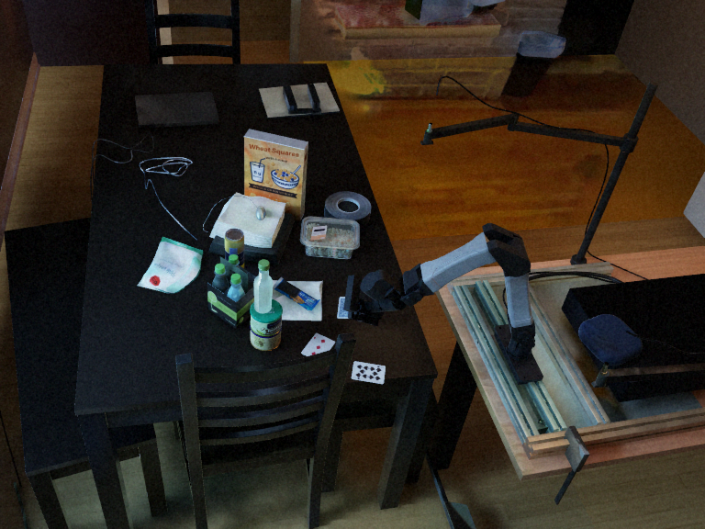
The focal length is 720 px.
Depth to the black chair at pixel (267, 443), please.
In camera coordinates, the black chair at pixel (267, 443) has a depth of 6.9 ft.

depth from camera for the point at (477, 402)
The camera is separated from the point at (477, 402) by 9.3 ft.

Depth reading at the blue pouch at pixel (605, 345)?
Measured from the camera, the blue pouch at pixel (605, 345) is 6.3 ft away.

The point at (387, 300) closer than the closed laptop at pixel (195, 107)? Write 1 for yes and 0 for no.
1

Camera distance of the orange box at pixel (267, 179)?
The orange box at pixel (267, 179) has a depth from the camera of 7.6 ft.

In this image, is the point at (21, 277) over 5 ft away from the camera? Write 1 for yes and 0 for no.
1

